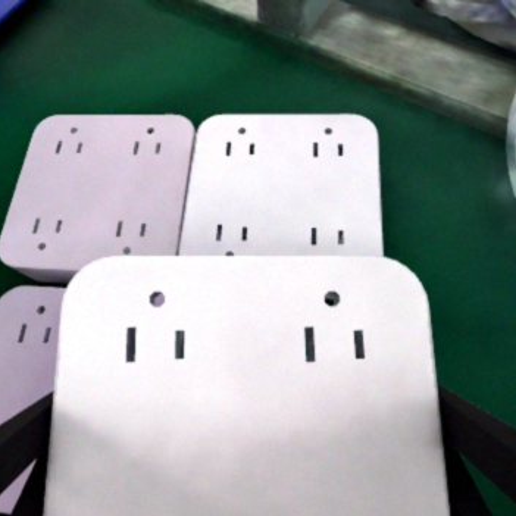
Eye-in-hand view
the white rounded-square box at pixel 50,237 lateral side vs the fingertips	left
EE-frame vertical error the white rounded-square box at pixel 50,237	1 centimetre up
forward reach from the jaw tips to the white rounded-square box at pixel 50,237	9 centimetres
